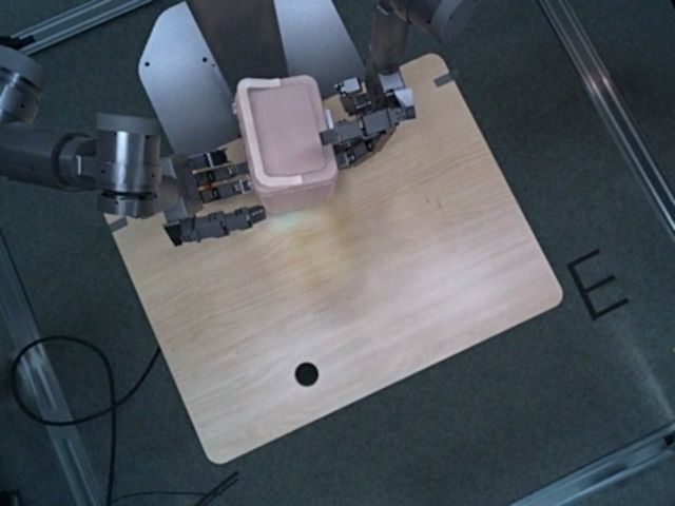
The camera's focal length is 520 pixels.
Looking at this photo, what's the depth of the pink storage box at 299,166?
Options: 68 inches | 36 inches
36 inches
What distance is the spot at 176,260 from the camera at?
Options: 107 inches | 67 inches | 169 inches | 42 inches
42 inches
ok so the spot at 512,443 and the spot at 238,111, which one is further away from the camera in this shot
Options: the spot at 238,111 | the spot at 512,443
the spot at 512,443
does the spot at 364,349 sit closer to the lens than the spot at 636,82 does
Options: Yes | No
Yes
